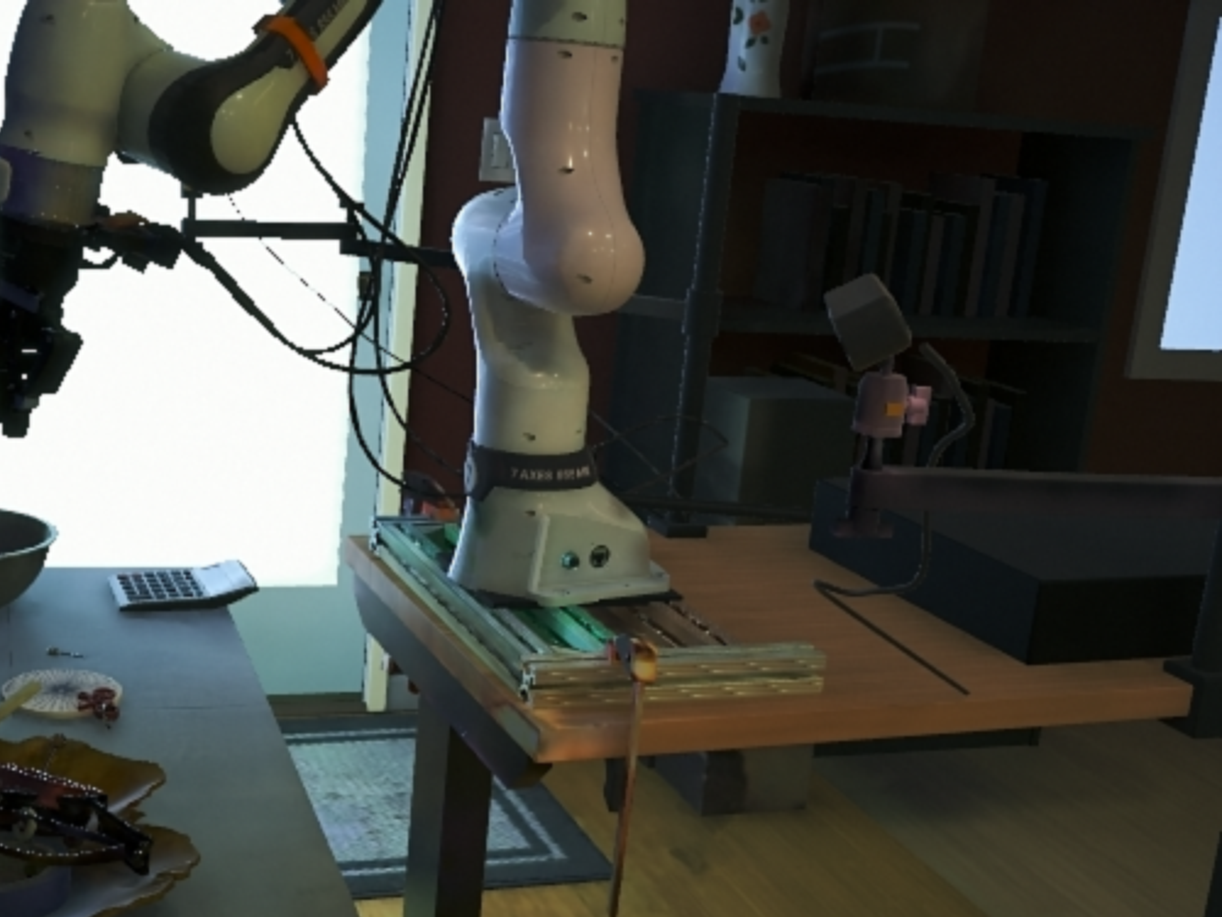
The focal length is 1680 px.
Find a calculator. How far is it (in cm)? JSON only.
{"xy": [184, 588], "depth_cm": 174.6}
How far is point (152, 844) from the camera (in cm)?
107.3
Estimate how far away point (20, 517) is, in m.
1.759
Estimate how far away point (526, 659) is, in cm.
147.9
